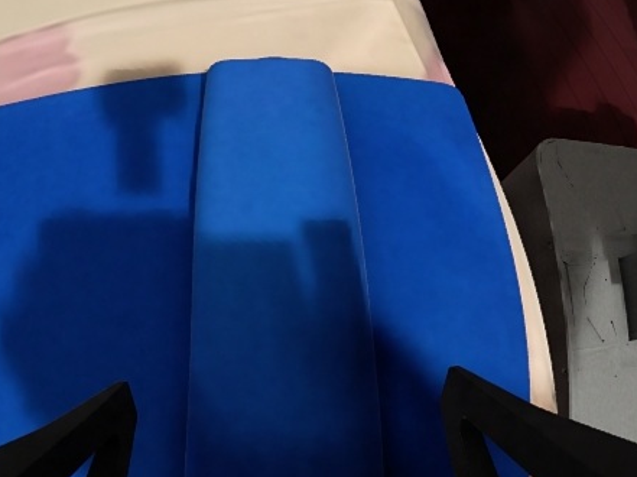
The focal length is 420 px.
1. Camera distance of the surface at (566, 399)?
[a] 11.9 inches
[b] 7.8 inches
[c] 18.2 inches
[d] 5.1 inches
c
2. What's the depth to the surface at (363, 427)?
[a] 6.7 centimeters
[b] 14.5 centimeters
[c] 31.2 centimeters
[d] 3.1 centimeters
b
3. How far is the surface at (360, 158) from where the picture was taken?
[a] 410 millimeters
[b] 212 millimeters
b
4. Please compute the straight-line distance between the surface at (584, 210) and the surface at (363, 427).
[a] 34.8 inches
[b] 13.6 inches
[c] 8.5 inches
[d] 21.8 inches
d
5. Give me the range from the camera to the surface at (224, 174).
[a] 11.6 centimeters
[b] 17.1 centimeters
b
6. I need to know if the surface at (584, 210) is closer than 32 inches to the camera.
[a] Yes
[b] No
a
